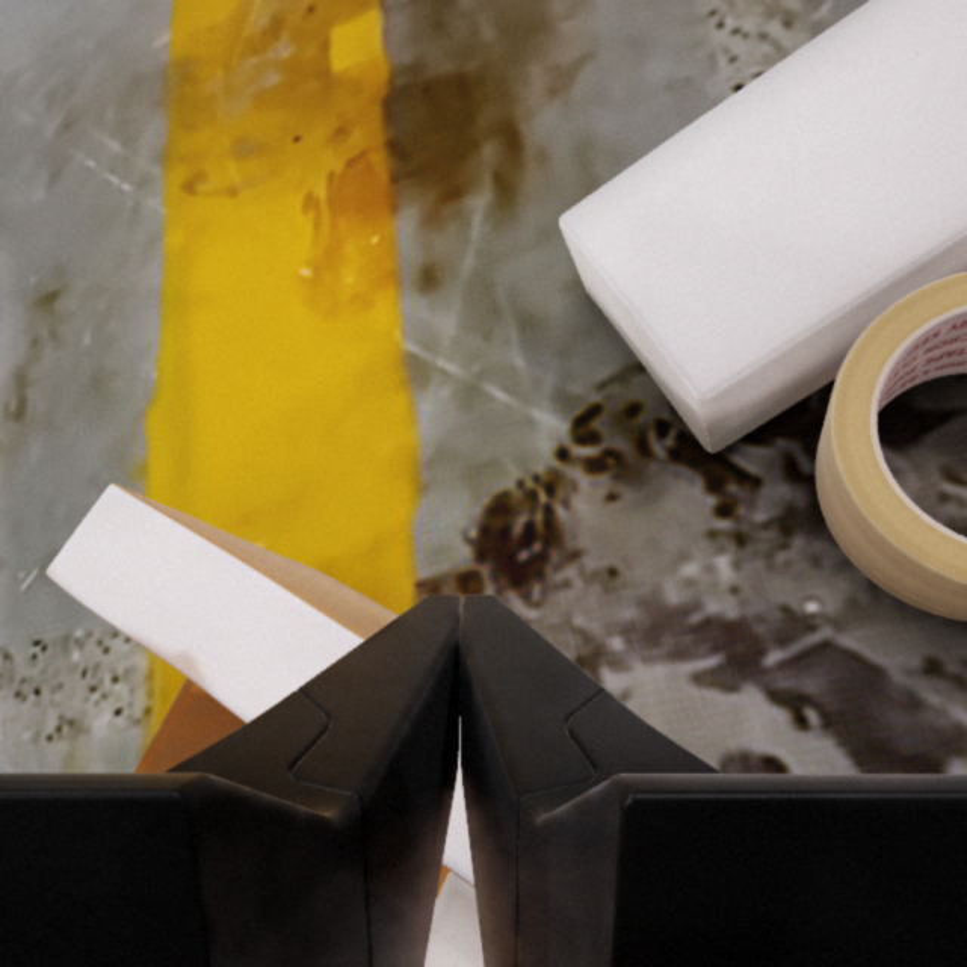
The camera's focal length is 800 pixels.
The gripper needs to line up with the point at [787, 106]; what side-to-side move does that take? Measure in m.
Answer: Right 0.105 m.
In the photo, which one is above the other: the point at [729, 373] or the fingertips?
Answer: The point at [729, 373].
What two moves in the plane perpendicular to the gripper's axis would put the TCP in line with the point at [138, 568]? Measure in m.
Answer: Left 0.088 m and down 0.036 m.
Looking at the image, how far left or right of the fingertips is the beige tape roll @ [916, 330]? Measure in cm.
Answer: Right 13.0 cm.
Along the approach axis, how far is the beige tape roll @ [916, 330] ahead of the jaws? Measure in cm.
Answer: Approximately 14.5 cm.
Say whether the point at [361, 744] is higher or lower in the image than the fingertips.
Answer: Lower.
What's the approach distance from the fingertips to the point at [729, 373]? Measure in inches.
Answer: Approximately 6.1 in.
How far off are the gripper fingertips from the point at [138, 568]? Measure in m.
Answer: Approximately 0.141 m.
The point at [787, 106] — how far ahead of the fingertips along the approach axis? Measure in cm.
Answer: Approximately 20.1 cm.
